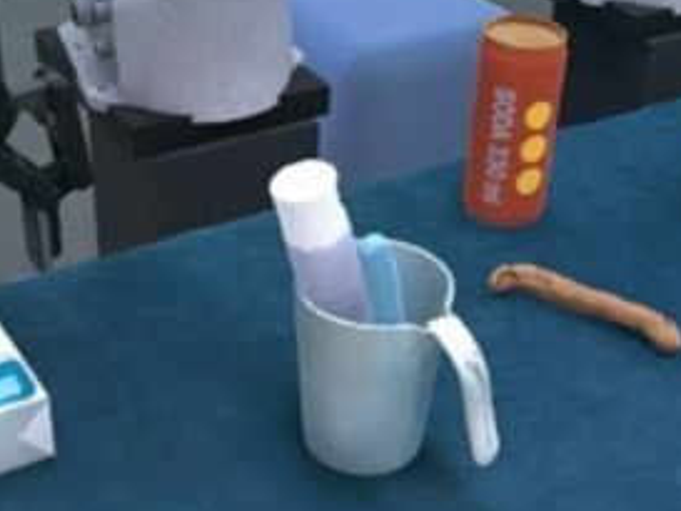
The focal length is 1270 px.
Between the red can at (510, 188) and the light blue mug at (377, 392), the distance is 11.0 inches.
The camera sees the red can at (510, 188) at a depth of 34.0 inches.
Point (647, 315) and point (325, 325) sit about 10.0 inches from each other.
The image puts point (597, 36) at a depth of 48.7 inches.
